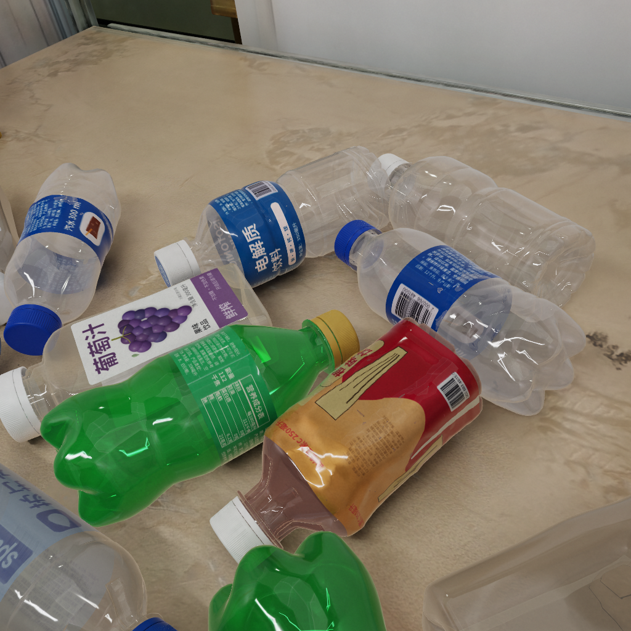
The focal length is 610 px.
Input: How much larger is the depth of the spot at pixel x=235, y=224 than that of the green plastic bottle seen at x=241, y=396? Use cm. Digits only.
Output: 9.0
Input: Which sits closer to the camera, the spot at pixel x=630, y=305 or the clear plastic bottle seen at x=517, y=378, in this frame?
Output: clear plastic bottle seen at x=517, y=378
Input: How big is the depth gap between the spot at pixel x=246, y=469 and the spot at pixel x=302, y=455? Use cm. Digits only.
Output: 5.7
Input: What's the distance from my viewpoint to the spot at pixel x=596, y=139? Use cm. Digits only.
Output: 51.3
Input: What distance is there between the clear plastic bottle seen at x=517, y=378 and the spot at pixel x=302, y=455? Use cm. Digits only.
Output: 11.0
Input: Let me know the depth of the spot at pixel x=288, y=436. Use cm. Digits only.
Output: 26.8
